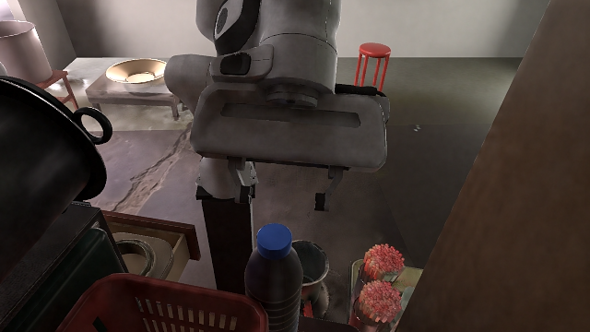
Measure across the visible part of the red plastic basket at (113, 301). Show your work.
True size ≈ 15.8 cm
Edge pixels: (76, 302), (259, 302)
Size in the image = 259 - 76 = 183 px
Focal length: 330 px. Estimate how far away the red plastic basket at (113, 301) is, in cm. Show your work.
Depth = focal length · true size / size in the image = 330 · 15.8 / 183 = 28.5 cm
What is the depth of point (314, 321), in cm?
70.4
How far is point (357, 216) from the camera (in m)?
2.040
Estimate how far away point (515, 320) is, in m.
0.149
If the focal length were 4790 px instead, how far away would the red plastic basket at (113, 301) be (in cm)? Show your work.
Depth = focal length · true size / size in the image = 4790 · 15.8 / 183 = 413.6 cm
